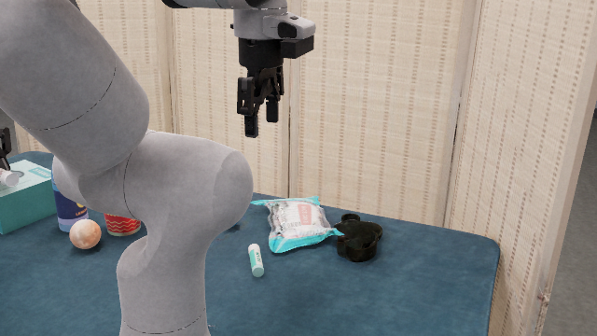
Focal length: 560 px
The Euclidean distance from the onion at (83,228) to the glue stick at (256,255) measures 0.37 m.
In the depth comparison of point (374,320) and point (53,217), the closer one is point (374,320).
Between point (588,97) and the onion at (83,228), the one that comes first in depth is point (588,97).
